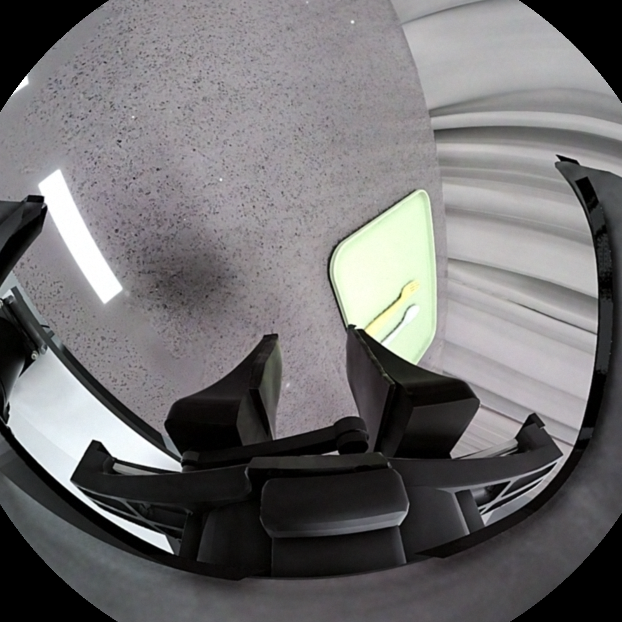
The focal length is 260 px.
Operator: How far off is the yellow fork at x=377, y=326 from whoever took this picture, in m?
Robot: 0.382m
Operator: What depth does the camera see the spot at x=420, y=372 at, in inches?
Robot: 2.7in
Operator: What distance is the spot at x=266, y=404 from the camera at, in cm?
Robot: 8.0cm
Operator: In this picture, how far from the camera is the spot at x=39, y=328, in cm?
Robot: 17.5cm
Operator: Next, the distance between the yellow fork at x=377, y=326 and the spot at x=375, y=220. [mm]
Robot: 161mm
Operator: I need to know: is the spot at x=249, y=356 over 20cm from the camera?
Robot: no
